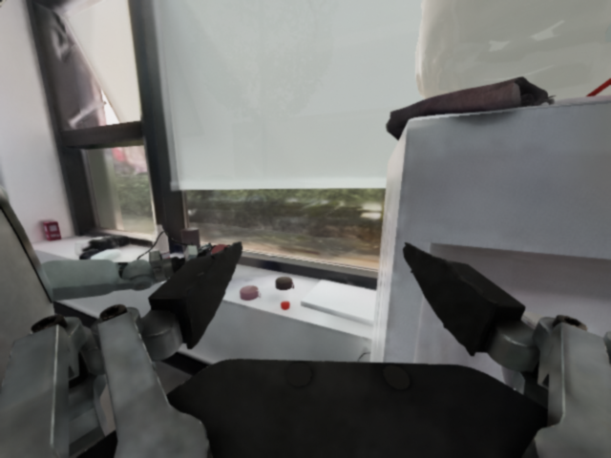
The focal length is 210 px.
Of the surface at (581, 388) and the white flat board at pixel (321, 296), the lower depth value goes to the surface at (581, 388).
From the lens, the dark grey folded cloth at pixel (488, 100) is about 144 millimeters away.
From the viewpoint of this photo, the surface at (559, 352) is 42 millimeters away.
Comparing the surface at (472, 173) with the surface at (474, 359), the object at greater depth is the surface at (474, 359).
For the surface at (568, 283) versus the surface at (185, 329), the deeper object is the surface at (568, 283).
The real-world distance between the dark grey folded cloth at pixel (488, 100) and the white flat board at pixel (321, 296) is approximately 697 millimeters.
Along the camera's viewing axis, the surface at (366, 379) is 42 millimeters out.
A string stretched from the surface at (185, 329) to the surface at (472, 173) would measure 204 millimeters.
